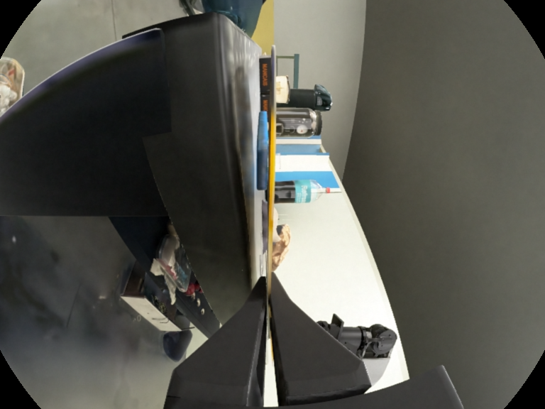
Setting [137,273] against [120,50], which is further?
[137,273]

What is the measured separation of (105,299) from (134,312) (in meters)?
0.391

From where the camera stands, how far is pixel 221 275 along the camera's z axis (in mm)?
126

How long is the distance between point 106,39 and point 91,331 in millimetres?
1954

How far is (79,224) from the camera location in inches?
35.03

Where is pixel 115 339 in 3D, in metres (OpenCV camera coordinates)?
(-1.118, 0.957, 1.005)

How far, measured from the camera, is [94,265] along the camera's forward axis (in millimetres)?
979

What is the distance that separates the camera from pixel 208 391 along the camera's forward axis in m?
0.032

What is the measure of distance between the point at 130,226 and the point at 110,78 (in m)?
0.890

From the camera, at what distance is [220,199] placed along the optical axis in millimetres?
87

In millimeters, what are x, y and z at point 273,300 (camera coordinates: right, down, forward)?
(0, 35, 73)

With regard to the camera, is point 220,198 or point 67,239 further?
point 67,239

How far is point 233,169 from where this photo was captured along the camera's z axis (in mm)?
79

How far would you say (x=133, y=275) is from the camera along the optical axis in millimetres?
1374

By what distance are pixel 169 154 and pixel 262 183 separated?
0.220m

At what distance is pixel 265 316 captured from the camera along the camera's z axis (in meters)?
0.095
